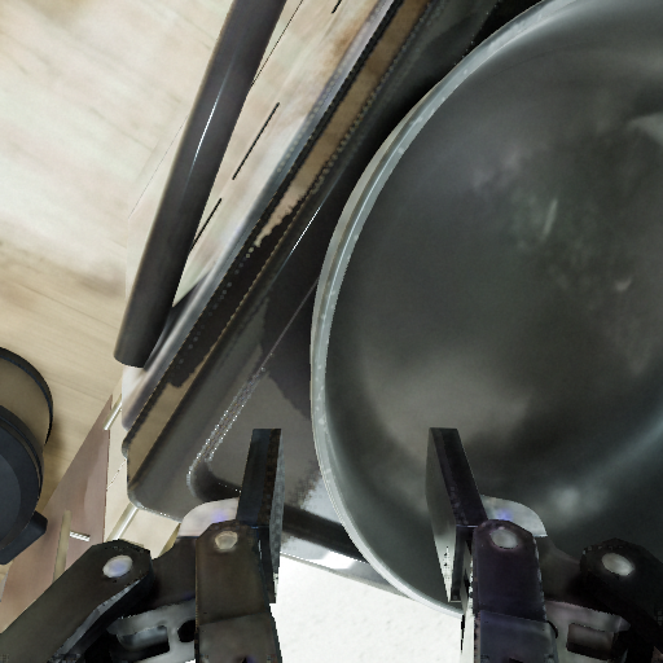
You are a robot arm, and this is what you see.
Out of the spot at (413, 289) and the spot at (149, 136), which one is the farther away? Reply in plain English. Of the spot at (413, 289) and the spot at (149, 136), the camera is farther from the spot at (149, 136).
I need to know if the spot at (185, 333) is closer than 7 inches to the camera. No.
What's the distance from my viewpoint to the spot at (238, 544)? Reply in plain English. The distance between the camera and the spot at (238, 544) comes out to 4.3 inches.
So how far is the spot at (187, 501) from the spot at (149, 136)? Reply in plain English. The distance from the spot at (187, 501) to the spot at (149, 136) is 36.8 inches.
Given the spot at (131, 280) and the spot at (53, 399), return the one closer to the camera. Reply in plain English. Of the spot at (131, 280) and the spot at (53, 399), nearest the camera position is the spot at (131, 280).
